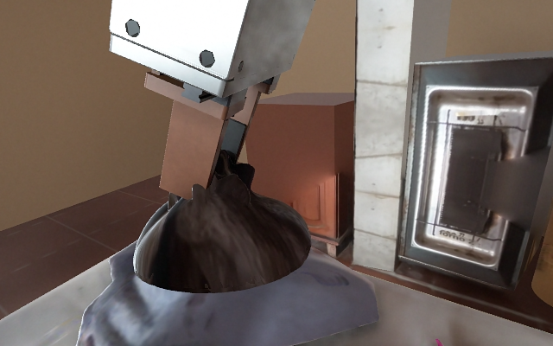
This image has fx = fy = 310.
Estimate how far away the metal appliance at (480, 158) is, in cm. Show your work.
Physical span ≈ 83.9 cm
Edges: (471, 278), (489, 53)
Span in the image = √((489 − 471)² + (278 − 53)²) = 226 px
Depth = focal length × physical span ÷ span in the image = 310 × 83.9 ÷ 226 = 115.1 cm
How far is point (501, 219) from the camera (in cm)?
108.7
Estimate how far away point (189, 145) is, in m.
0.16
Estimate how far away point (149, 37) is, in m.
0.10
